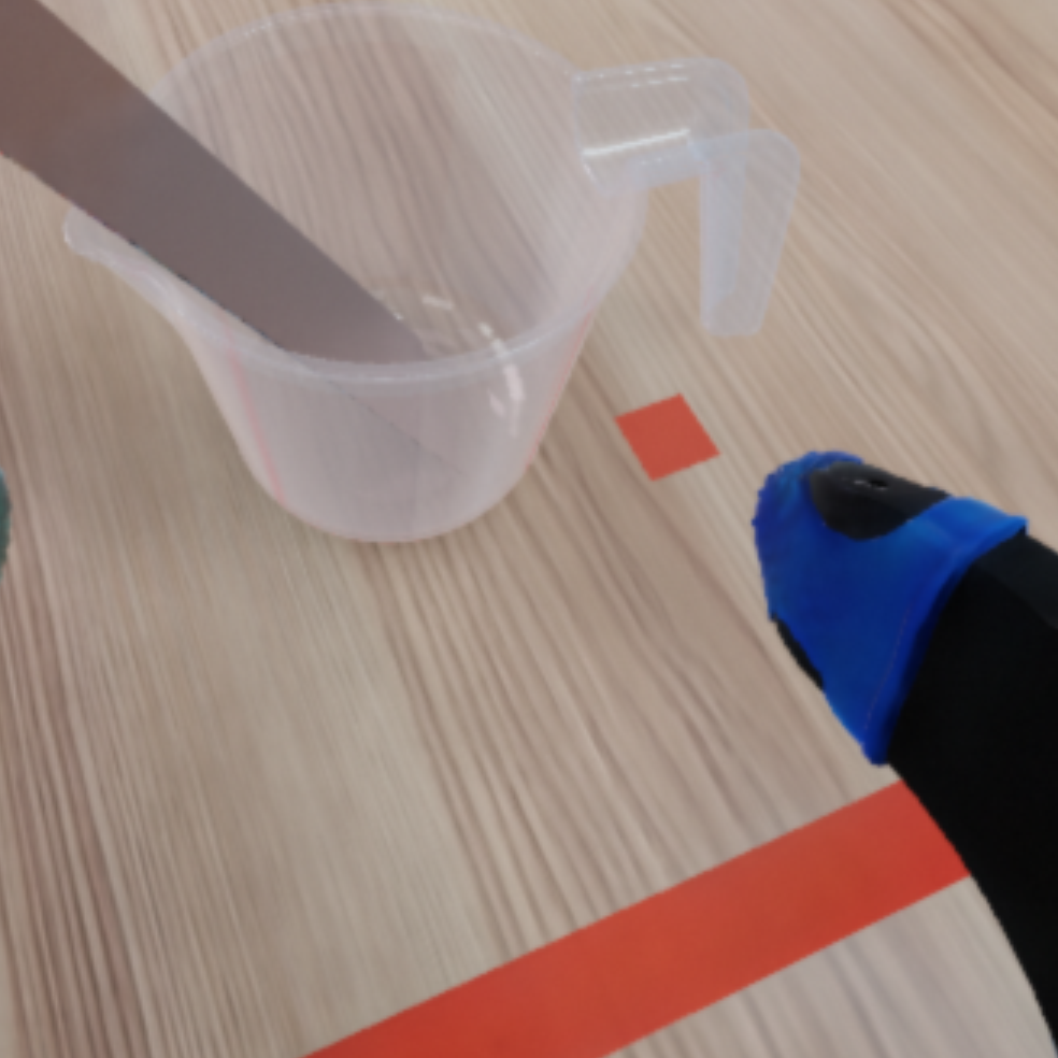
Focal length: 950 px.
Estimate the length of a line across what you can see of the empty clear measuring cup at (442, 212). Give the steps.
Actual size: about 9.2 cm
Edge pixels: (305, 6), (560, 389)
Size in pixels = sqrt((560 - 305)^2 + (389 - 6)^2) = 460 px
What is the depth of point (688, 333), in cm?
25.9
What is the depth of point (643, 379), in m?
0.251
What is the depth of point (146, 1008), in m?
0.178
